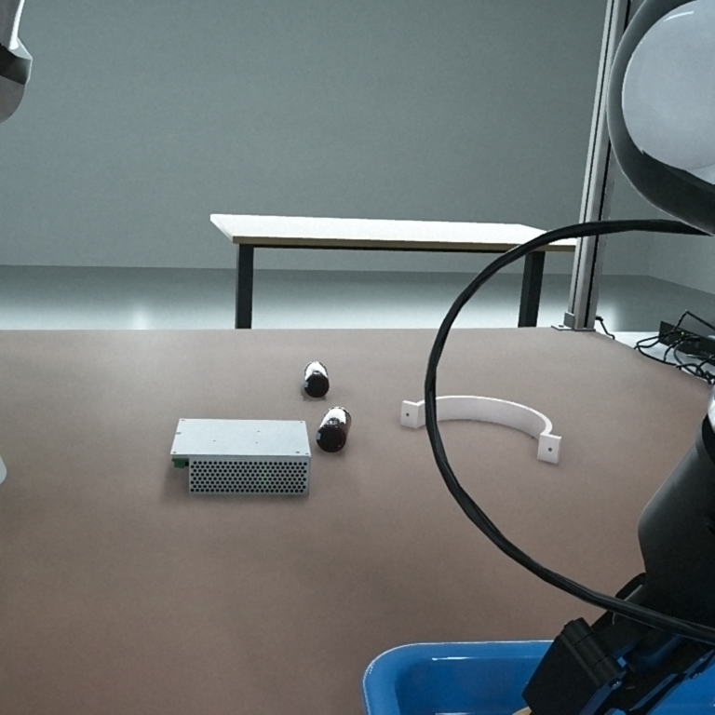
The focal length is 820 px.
**Question:** Which one is closer to the lens, the electrolytic capacitor at x=311, y=374 or the silver power supply at x=248, y=459, in this image?
**Answer:** the silver power supply

**Question:** Could you check if the point at x=62, y=374 is closer to the camera than 200 cm? Write 1 for yes and 0 for no.
**Answer:** 1

**Question:** Can you tell if the point at x=240, y=637 is more than 100 cm away from the camera? Write 1 for yes and 0 for no.
**Answer:** 0

**Question:** Is the dark brown cylinder at x=326, y=439 farther from the camera than the point at x=169, y=402, or is it the other way around?
**Answer:** the point at x=169, y=402

**Question:** Along the viewing direction, how far away is the point at x=699, y=225?
**Answer:** 27 cm

**Question:** Compare the depth of the white curved bracket at x=531, y=420 and the point at x=29, y=567. Which is farther?
**Answer:** the white curved bracket at x=531, y=420

